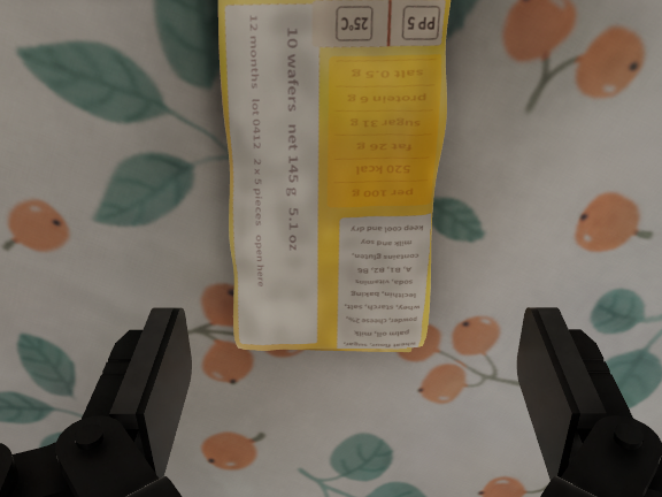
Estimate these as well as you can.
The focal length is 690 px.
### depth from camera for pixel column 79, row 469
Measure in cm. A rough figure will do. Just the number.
12

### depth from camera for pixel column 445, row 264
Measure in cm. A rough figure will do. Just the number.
27

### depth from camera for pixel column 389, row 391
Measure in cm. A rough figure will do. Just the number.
31

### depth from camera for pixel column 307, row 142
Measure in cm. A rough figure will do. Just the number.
22

